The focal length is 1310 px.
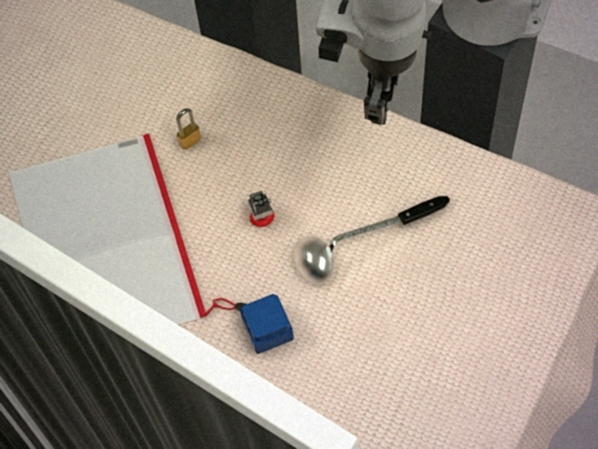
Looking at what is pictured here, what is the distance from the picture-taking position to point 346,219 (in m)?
1.964

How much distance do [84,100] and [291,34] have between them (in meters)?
0.689

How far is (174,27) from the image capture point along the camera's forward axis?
212.9 centimetres

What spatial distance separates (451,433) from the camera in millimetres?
1812

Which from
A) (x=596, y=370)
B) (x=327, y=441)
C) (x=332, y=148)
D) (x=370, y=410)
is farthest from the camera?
(x=596, y=370)

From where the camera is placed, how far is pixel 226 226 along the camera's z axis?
1.967m

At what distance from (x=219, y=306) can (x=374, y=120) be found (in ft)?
1.267

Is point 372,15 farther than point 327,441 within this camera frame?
Yes

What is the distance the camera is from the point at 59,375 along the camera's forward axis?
1.242 meters

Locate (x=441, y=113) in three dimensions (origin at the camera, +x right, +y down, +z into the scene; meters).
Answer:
(0.253, -0.198, 2.329)

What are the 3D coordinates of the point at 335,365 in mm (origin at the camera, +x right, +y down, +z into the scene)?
(52, 201, 1863)

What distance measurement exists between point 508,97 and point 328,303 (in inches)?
22.90

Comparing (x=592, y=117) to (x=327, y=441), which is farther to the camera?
(x=592, y=117)

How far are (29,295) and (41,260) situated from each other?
0.098 metres

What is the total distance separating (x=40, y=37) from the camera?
2.132m

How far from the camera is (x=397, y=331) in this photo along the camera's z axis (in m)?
1.881

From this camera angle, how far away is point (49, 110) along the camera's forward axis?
81.52 inches
